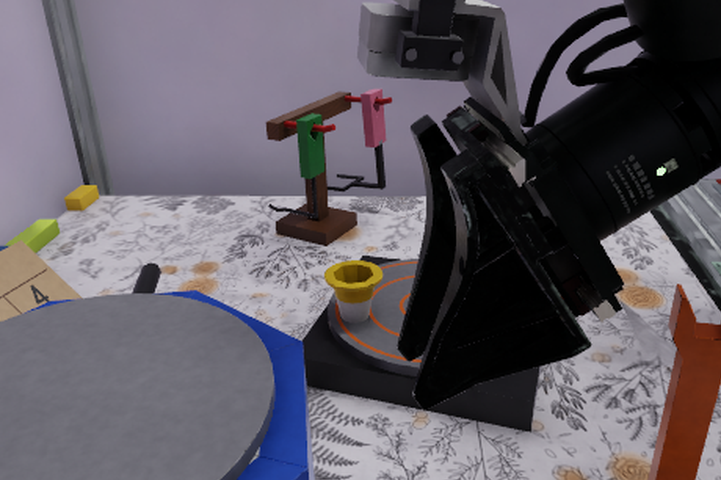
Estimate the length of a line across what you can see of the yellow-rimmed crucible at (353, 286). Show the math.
Physical size: about 4.9 cm
Opposite edges: (353, 260), (353, 322)
Size in the image = 322 - 260 = 62 px
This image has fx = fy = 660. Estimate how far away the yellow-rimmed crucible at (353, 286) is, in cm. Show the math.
Distance from the camera = focal length * physical size / size in the image = 660 * 4.9 / 62 = 52.2 cm
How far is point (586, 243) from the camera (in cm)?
25.7
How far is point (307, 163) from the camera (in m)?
0.638
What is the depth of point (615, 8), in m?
0.266
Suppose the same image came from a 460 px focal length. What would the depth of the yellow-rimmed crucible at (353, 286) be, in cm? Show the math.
Distance from the camera = focal length * physical size / size in the image = 460 * 4.9 / 62 = 36.4 cm
